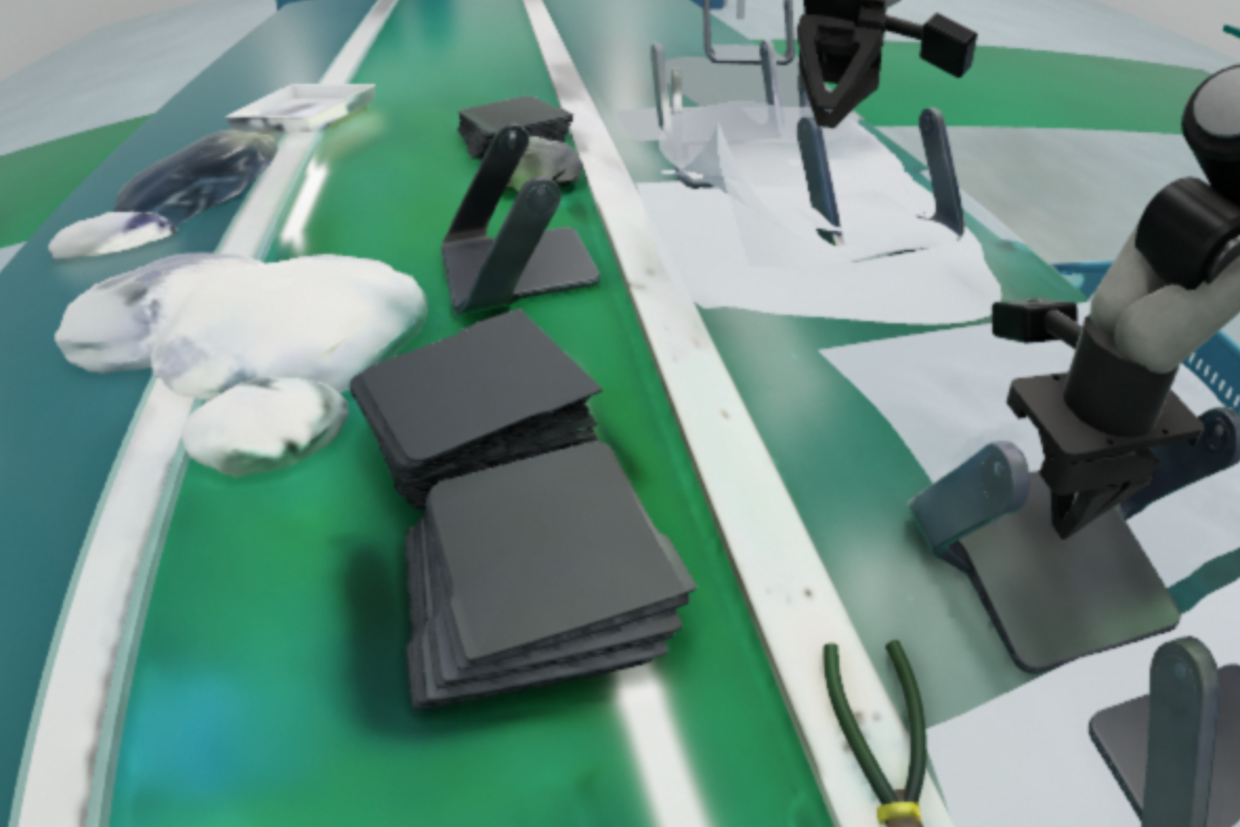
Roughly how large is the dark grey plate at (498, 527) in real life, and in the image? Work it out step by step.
Actual size ≈ 12.6 cm
Edge pixels: (449, 573), (649, 516)
Size in the image = √((649 − 449)² + (573 − 516)²) = 208 px
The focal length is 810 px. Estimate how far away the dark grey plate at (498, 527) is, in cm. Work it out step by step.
Distance from the camera = focal length × actual size / size in the image = 810 × 12.6 / 208 = 49.1 cm
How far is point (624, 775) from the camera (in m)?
0.384
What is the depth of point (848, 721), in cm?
39.5
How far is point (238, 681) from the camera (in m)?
0.402
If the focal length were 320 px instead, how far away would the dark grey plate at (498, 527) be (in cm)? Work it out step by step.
Distance from the camera = focal length × actual size / size in the image = 320 × 12.6 / 208 = 19.4 cm
